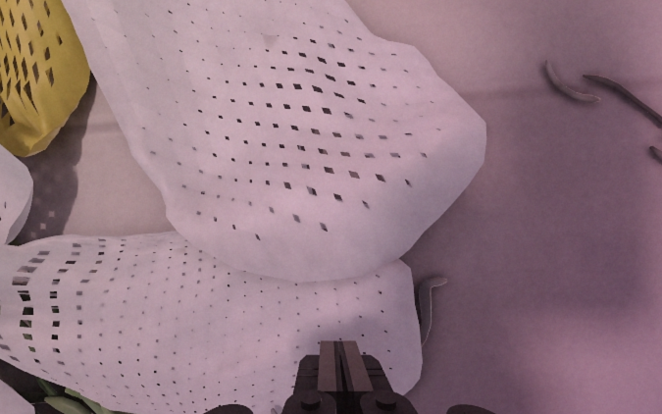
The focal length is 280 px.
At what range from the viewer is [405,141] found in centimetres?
16.8

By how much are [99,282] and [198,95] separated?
139 millimetres

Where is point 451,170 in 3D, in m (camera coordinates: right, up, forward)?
(0.071, 0.022, 0.165)

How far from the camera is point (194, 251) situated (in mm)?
184

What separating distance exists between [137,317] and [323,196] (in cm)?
14.6

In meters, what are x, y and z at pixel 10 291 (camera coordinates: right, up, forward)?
(-0.201, -0.053, 0.168)

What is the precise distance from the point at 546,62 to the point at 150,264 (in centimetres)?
32.3

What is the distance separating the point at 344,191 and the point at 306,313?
0.087m

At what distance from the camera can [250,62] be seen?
0.181 m

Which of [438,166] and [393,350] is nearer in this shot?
[438,166]

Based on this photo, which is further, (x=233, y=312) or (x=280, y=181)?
(x=233, y=312)

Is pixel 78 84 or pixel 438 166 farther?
pixel 78 84

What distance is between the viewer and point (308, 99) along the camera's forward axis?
7.10 inches

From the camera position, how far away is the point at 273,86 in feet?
0.596

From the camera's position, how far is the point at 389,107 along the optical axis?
184 mm

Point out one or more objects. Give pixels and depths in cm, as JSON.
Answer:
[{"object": "thin grey strand", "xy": [427, 303], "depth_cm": 21.3}, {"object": "yellow foam fruit net", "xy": [60, 103], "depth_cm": 18.7}]

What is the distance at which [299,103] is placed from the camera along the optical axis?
0.181 m

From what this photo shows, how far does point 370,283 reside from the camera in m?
0.178
